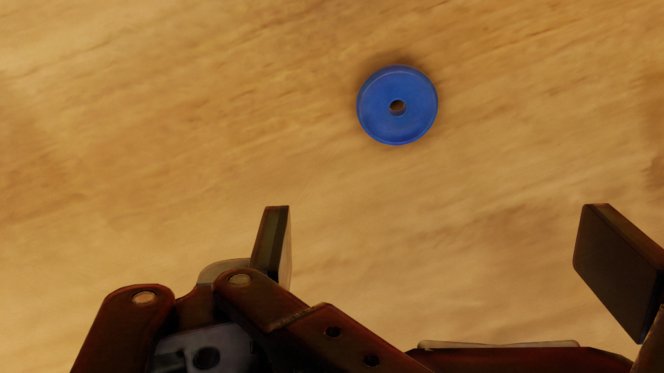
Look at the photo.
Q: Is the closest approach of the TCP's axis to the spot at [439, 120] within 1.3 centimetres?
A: no
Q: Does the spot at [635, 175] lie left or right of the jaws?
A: right
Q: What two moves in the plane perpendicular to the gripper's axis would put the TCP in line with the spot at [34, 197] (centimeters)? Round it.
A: left 18, down 4
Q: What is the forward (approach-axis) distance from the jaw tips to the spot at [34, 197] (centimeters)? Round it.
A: 10
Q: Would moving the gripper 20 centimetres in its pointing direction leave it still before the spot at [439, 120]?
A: no
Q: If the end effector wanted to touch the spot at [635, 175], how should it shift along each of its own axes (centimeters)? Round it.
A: right 13, down 3, forward 10
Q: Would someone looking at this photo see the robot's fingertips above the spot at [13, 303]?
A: yes
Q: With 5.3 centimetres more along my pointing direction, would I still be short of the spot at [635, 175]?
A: yes
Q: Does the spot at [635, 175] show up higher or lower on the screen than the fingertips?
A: higher
